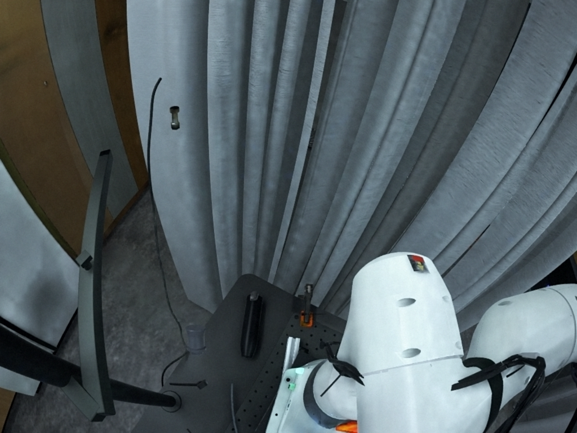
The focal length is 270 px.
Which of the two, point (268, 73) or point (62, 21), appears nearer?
point (268, 73)

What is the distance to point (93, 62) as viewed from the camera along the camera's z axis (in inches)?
36.97

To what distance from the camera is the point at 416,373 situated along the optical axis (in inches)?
6.61

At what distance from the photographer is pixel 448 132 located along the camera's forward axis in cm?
55.3

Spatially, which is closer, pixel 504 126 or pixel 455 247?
pixel 504 126

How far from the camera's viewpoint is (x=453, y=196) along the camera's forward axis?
0.68 meters

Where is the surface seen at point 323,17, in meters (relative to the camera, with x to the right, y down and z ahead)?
(0.060, -0.347, 0.373)

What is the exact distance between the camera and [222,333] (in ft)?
1.88

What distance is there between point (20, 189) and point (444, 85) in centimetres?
183.3

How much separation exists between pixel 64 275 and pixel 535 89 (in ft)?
6.45

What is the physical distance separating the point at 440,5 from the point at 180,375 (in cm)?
94.4

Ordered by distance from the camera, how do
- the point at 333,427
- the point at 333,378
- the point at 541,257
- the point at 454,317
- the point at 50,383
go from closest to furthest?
the point at 50,383 → the point at 454,317 → the point at 333,378 → the point at 333,427 → the point at 541,257

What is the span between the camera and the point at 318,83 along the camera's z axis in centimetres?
45.3

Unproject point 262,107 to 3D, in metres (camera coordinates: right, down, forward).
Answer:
(-0.053, -0.225, 0.522)

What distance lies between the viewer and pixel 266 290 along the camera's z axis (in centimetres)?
66.0

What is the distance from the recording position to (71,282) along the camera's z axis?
109.2 cm

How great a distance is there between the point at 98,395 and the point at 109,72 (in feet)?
5.07
